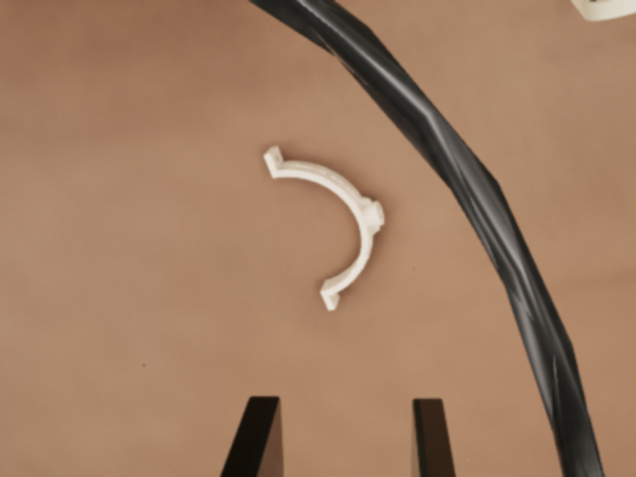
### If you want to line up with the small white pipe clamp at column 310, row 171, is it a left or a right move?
left

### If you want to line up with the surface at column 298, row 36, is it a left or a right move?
left

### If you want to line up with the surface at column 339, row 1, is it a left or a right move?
left

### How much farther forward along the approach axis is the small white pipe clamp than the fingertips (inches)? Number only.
15.8

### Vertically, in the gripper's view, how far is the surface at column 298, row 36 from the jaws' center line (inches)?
3.6 up

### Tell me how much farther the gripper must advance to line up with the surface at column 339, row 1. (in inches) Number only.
15.6

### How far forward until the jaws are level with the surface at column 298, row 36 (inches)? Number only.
15.9

